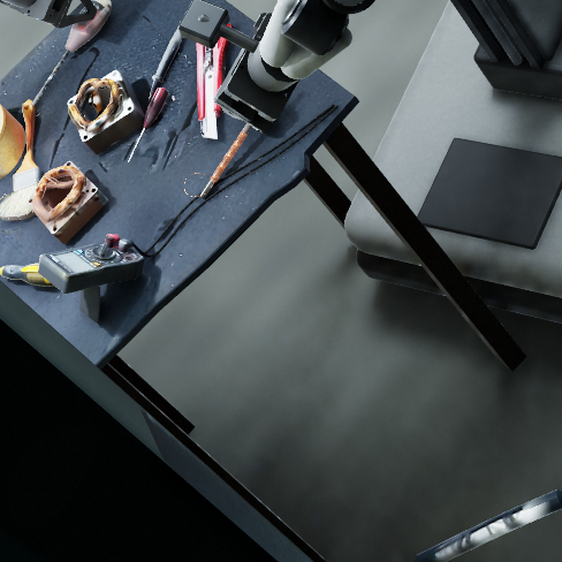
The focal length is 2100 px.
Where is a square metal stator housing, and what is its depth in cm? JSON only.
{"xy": [91, 108], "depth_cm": 269.6}
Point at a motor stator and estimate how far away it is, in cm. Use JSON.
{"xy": [74, 192], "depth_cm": 259.2}
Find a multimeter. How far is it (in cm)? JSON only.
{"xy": [82, 273], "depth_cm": 245.4}
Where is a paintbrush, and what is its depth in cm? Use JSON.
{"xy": [20, 206], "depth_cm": 267.8}
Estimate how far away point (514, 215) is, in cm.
297.6
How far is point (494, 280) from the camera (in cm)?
300.1
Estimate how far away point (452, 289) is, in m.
2.901
